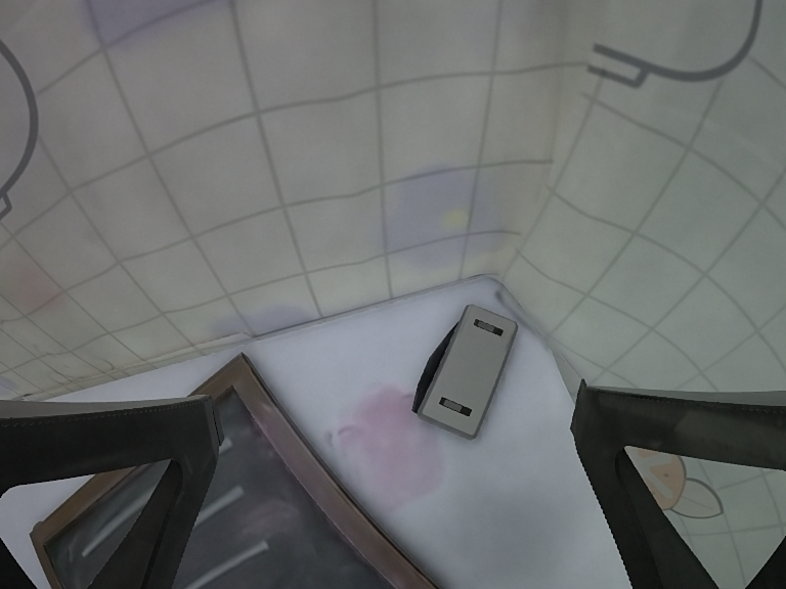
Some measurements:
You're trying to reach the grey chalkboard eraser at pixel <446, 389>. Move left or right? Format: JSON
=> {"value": "right"}
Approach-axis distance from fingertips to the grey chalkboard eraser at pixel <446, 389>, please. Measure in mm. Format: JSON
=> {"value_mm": 188}
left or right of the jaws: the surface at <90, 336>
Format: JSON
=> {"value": "left"}
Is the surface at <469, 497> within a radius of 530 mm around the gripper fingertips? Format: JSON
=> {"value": true}
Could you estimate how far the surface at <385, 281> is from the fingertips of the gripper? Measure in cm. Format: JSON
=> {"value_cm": 24.6}
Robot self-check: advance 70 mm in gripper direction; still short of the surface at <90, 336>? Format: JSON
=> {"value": true}
